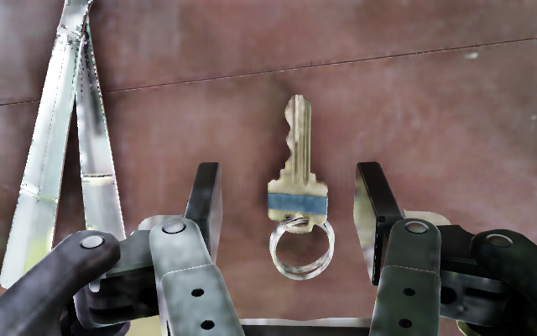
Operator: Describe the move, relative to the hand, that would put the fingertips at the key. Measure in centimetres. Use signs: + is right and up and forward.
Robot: (0.5, -0.9, 1.0)
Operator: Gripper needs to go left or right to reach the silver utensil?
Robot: left
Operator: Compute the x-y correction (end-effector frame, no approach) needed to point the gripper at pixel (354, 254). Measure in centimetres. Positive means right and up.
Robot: (2.6, -3.8)
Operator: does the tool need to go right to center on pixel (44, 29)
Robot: no
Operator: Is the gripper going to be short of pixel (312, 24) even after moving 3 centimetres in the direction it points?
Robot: no
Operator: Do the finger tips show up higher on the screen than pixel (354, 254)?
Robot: yes
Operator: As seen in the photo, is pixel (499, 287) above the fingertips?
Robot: no
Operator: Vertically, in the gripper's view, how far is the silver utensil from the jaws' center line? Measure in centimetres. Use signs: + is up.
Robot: 1.2
